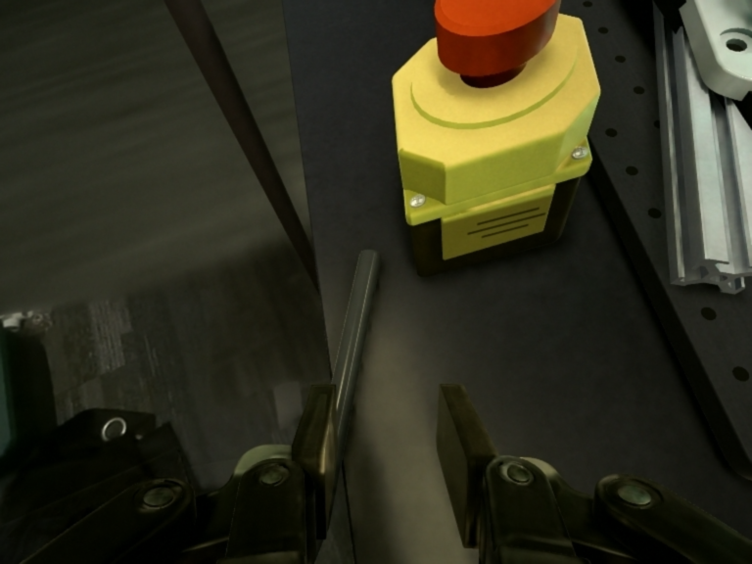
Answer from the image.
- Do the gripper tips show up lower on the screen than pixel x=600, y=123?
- yes
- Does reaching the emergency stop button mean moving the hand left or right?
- right
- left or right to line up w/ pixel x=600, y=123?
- right
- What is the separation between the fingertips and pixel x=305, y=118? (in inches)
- 8.1 in
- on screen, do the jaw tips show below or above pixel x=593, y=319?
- below
